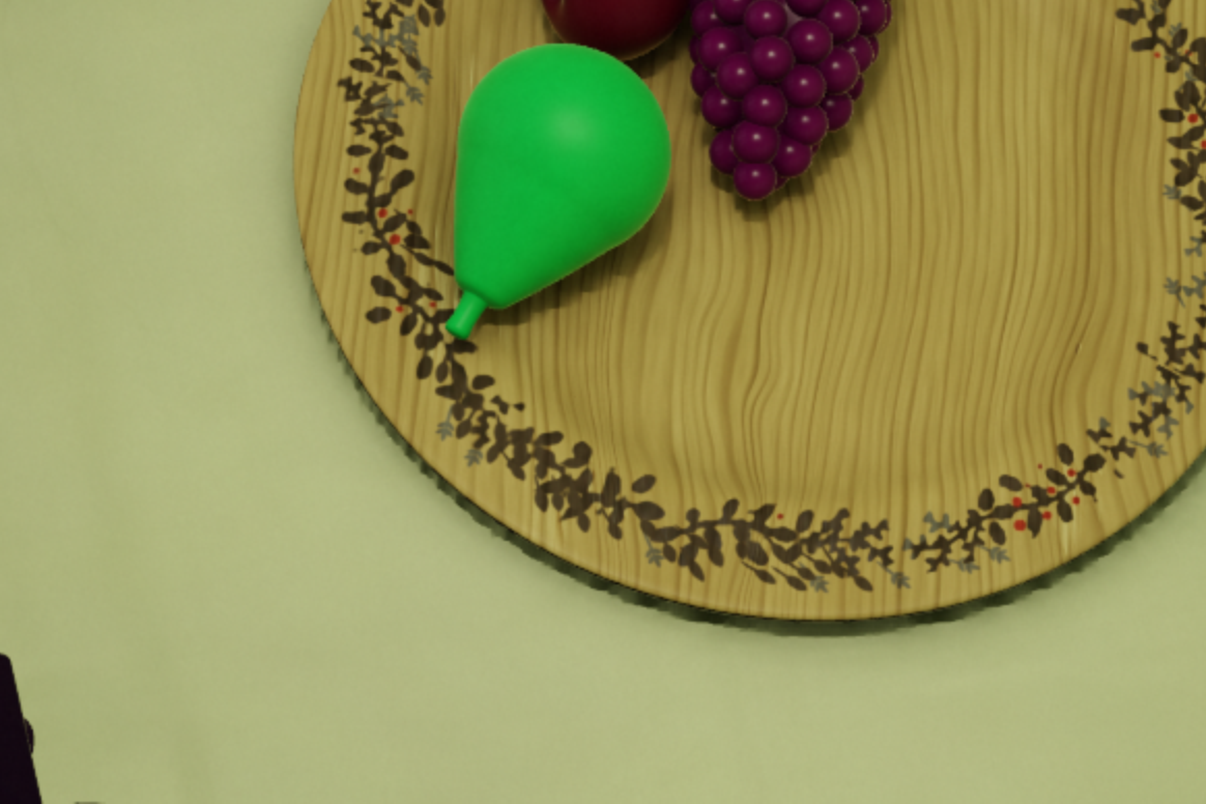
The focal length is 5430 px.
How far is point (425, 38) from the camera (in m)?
1.716
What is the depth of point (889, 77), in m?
1.739
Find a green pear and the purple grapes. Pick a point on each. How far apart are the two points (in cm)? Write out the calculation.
Green pear: at (562, 173), depth ~ 163.8 cm
Purple grapes: at (809, 23), depth ~ 168.6 cm
Difference across the image ~ 8.9 cm
Depth difference = 168.6 - 163.8 = 4.8 cm
Distance = sqrt(difference across the image**2 + depth difference**2) = sqrt(8.9**2 + 4.8**2) = 10.1 cm
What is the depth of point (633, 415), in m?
1.668
